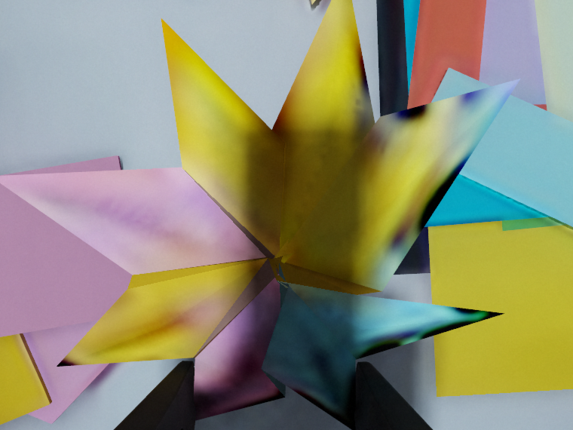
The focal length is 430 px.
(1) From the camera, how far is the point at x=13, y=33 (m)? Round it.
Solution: It's 0.19 m away.
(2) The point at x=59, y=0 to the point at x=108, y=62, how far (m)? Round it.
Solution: Estimated: 0.03 m.
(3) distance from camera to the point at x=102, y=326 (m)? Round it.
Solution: 0.09 m from the camera.
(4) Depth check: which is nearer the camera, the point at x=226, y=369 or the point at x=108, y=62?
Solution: Should be the point at x=226, y=369.
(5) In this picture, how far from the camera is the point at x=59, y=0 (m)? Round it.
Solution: Roughly 0.19 m from the viewpoint.
